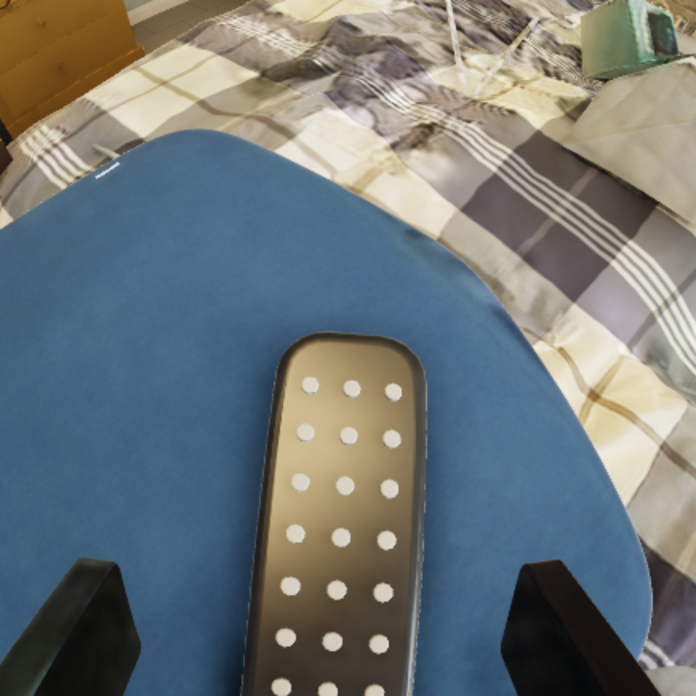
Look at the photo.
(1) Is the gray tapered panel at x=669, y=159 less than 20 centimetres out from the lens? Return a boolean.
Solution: false
